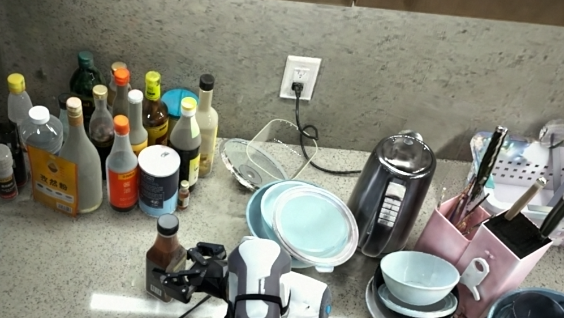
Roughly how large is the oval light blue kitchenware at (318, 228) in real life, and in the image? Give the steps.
True size ≈ 19.1 cm
Opposite edges: (275, 200), (354, 252)
Size in the image = √((354 − 275)² + (252 − 200)²) = 95 px
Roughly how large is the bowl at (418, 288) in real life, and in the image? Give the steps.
True size ≈ 13.6 cm
Opposite edges: (382, 272), (455, 284)
Size in the image = √((455 − 382)² + (284 − 272)²) = 74 px
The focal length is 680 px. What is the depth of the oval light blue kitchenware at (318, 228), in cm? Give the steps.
Distance from the camera = focal length × true size ÷ size in the image = 680 × 19.1 ÷ 95 = 136.7 cm
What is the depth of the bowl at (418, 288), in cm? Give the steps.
Distance from the camera = focal length × true size ÷ size in the image = 680 × 13.6 ÷ 74 = 125.0 cm
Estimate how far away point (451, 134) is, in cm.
163.2
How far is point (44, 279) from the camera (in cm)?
139.2
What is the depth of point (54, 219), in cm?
148.5
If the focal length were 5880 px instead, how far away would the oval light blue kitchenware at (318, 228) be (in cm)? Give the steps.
Distance from the camera = focal length × true size ÷ size in the image = 5880 × 19.1 ÷ 95 = 1182.2 cm
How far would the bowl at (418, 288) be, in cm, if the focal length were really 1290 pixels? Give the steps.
Distance from the camera = focal length × true size ÷ size in the image = 1290 × 13.6 ÷ 74 = 237.1 cm
